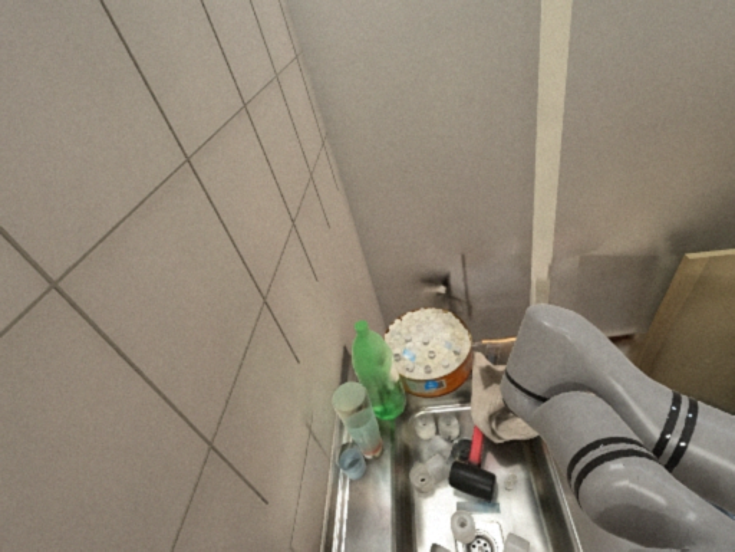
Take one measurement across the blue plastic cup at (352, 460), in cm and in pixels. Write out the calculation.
True span ≈ 8.0 cm
Edges: (339, 447), (365, 472)
Span in pixels = sqrt((365 - 339)^2 + (472 - 447)^2) = 36 px
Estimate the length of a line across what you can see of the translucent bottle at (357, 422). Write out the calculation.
True span ≈ 6.2 cm
Edges: (346, 428), (374, 414)
Span in pixels = sqrt((374 - 346)^2 + (428 - 414)^2) = 31 px
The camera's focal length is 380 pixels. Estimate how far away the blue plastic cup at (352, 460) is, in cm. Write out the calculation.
Depth = focal length * true span / span in pixels = 380 * 8.0 / 36 = 84.4 cm
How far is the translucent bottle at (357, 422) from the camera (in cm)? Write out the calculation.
Depth = focal length * true span / span in pixels = 380 * 6.2 / 31 = 76.0 cm
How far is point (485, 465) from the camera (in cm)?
90.2
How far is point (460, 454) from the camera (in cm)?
92.7
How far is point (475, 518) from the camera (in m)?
0.82
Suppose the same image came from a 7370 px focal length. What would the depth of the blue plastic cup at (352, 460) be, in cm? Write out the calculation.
Depth = focal length * true span / span in pixels = 7370 * 8.0 / 36 = 1637.8 cm
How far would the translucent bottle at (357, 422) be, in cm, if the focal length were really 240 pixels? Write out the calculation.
Depth = focal length * true span / span in pixels = 240 * 6.2 / 31 = 48.0 cm
